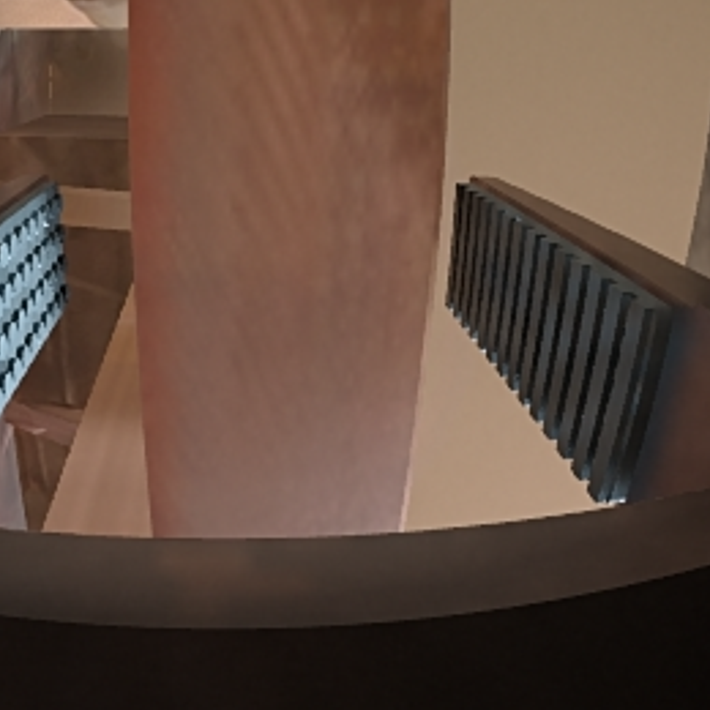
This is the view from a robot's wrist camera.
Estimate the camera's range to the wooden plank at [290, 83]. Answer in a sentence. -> Seen from the camera, the wooden plank at [290, 83] lies at a depth of 0.086 metres.
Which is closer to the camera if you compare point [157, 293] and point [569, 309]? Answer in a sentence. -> Between point [157, 293] and point [569, 309], the lens is nearest to point [569, 309].
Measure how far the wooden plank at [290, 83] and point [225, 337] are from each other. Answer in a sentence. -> The distance separating the wooden plank at [290, 83] and point [225, 337] is roughly 0.038 metres.
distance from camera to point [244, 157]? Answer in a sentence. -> In this image, the depth of point [244, 157] is roughly 0.089 metres.
